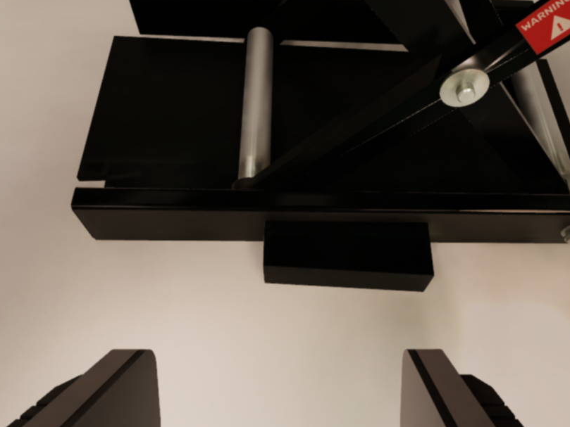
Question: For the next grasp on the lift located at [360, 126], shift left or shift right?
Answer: Right.

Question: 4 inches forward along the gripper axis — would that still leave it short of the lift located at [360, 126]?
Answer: Yep.

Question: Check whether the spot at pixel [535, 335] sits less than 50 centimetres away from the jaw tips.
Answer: Yep.

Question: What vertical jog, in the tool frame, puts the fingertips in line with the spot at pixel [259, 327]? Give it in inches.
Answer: 2.5 inches down.

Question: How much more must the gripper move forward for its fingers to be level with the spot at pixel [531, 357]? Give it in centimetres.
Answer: 21.6 centimetres.

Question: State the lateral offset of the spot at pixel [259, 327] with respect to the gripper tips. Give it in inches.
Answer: 1.3 inches to the left.

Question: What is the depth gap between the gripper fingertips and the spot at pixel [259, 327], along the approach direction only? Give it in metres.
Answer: 0.217 metres.

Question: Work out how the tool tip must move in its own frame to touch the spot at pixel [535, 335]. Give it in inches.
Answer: 6.3 inches to the right, 2.9 inches down, 8.9 inches forward.

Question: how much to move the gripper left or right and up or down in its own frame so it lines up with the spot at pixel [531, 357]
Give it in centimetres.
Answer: 15.3 centimetres to the right, 8.5 centimetres down.

